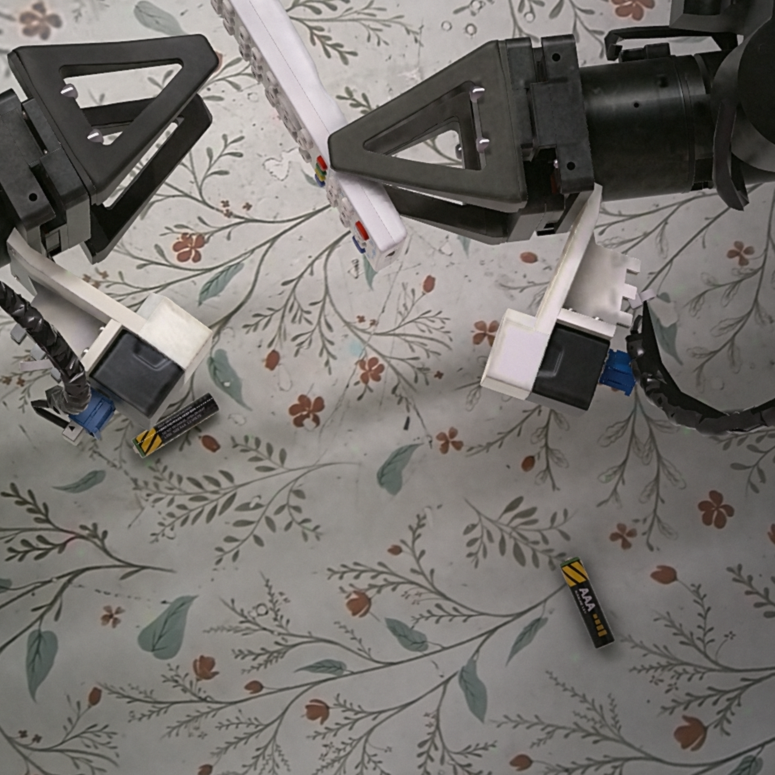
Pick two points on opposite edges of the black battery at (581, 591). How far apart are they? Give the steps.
Actual size ≈ 4.4 cm
Edges: (567, 557), (605, 645)
Size in the image = √((605 - 567)² + (645 - 557)²) = 96 px
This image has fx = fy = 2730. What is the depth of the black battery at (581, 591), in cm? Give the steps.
Depth = focal length · actual size / size in the image = 2730 · 4.4 / 96 = 125.1 cm
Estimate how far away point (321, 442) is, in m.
1.290
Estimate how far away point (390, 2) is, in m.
1.324
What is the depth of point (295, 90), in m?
1.118
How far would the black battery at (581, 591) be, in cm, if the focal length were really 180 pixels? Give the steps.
Depth = focal length · actual size / size in the image = 180 · 4.4 / 96 = 8.3 cm
